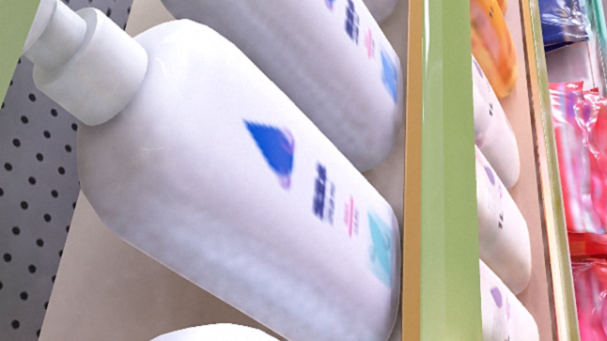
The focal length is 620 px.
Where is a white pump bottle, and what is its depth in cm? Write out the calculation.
Location: (287, 261)
Edge pixels: (196, 285), (307, 117)
Span in the image = √((307 - 196)² + (285 - 117)²) = 201 px
True span ≈ 9.0 cm
Distance from the camera = focal length × true span / span in the image = 620 × 9.0 / 201 = 27.8 cm
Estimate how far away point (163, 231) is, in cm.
22.6
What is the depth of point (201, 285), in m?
0.270
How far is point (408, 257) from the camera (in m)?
0.327
